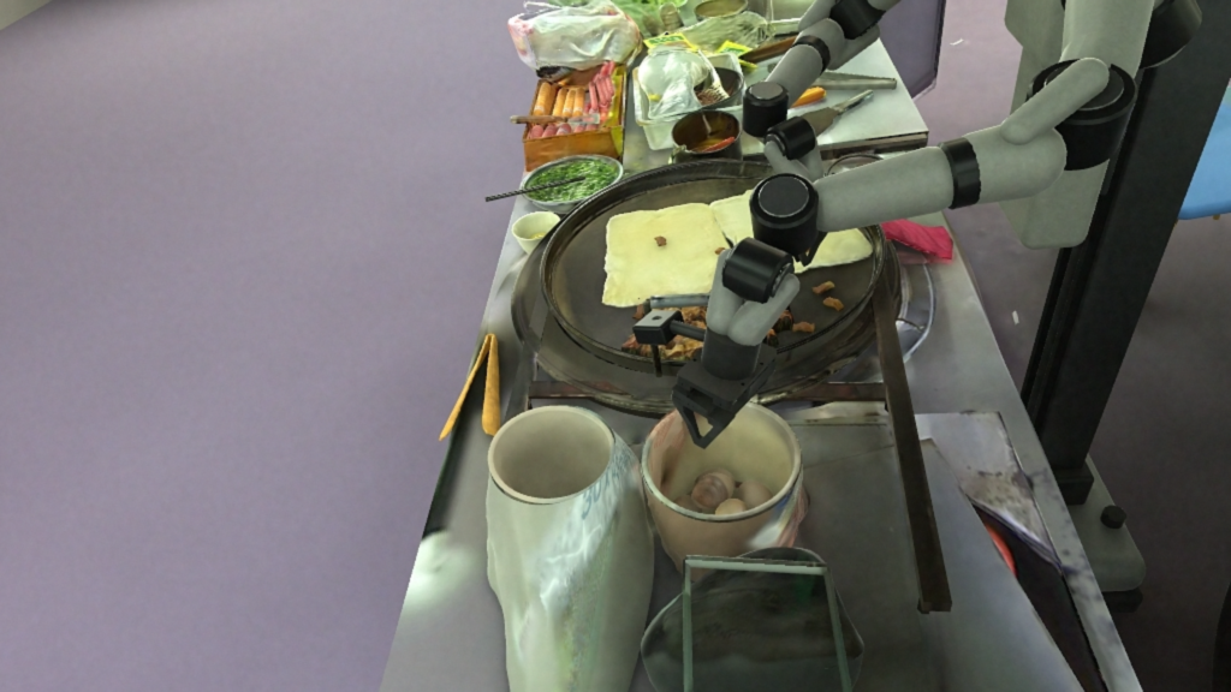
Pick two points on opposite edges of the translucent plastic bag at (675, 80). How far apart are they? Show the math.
Actual span ≈ 15.4 cm
Edge pixels: (642, 88), (707, 74)
Span in pixels = √((707 − 642)² + (88 − 74)²) = 66 px
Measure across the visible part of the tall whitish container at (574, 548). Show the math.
Actual span ≈ 20.9 cm
Edge pixels: (486, 548), (653, 548)
Span in pixels = 653 − 486 = 167 px
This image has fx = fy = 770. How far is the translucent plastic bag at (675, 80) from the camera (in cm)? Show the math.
Distance from the camera = focal length × actual span ÷ span in pixels = 770 × 15.4 ÷ 66 = 179.7 cm
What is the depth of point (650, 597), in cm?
95.0
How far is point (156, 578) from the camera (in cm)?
206.8
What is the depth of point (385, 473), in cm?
222.3
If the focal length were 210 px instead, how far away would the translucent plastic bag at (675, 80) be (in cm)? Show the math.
Distance from the camera = focal length × actual span ÷ span in pixels = 210 × 15.4 ÷ 66 = 49.0 cm
